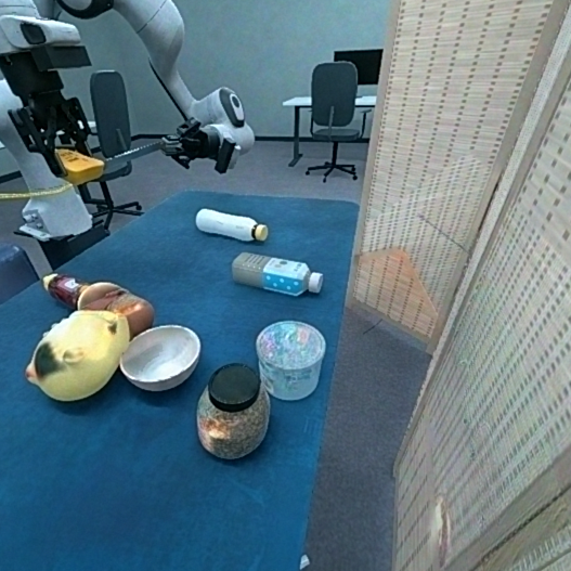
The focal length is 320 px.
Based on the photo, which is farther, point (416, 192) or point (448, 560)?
point (416, 192)

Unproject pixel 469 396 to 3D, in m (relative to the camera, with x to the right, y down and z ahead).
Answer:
(0.313, 0.193, 0.562)

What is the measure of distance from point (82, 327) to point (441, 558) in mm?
679

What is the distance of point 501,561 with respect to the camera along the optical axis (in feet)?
1.152

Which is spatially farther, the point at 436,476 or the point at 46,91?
the point at 436,476

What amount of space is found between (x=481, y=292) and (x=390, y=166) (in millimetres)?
894

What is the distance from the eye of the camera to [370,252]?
159.3 cm

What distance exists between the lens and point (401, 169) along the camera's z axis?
1335 millimetres

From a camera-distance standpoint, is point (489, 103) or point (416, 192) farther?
point (416, 192)

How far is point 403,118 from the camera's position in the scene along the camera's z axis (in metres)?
1.261

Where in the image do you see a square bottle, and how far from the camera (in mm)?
[294, 274], 664 mm

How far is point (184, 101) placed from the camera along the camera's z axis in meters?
0.948

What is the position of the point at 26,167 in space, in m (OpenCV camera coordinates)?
(-0.699, -0.313, 0.837)

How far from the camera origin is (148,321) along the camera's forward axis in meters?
0.528

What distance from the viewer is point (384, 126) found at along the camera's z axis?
52.12 inches

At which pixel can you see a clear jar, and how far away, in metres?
(220, 435), 0.355 metres

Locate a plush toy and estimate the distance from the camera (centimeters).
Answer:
(91, 360), 40.5 centimeters

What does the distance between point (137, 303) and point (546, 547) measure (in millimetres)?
566

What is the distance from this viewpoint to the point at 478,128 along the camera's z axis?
1.104m

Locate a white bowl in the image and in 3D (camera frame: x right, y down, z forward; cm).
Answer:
(164, 364), at (-20.6, 13.4, 51.5)

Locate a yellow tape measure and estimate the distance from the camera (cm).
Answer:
[76, 163], 55.1 cm

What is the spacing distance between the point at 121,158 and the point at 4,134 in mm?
374
